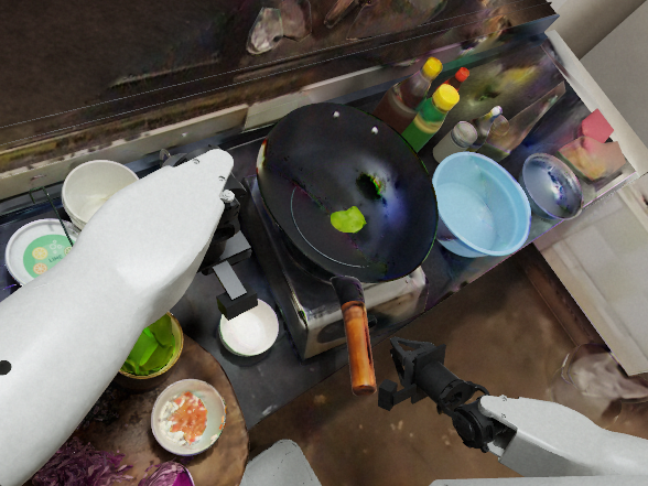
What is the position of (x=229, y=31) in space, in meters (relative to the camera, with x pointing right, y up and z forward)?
(-0.208, 0.468, 1.150)

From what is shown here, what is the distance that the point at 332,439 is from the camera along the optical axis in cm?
173.0

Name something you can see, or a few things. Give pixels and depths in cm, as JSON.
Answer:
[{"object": "soy sauce bottle", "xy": [395, 107], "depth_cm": 118.4}, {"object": "white bowl", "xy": [215, 417], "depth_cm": 82.0}, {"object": "light blue plastic basin", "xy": [479, 212], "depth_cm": 135.4}, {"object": "steel dish", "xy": [558, 182], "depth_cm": 152.3}, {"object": "black wok", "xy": [295, 153], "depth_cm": 99.1}]

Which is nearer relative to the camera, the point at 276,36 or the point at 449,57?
the point at 276,36

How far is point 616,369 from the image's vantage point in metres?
2.049

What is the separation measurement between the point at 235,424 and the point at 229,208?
46.1cm

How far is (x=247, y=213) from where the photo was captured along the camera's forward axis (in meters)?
1.038

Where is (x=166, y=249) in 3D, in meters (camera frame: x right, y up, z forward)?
(-0.133, -0.006, 0.440)

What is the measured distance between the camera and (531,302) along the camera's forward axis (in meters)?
2.311

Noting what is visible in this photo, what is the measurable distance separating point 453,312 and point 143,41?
1.566m

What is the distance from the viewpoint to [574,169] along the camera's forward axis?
1561 millimetres

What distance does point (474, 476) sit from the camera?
186.5 centimetres

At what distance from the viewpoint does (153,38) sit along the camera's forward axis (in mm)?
1065

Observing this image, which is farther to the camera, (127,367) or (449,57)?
(449,57)

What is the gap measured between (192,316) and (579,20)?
1857 mm

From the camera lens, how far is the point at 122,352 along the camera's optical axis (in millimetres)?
406

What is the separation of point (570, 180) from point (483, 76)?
0.417 metres

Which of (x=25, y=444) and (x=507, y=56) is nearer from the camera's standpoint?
(x=25, y=444)
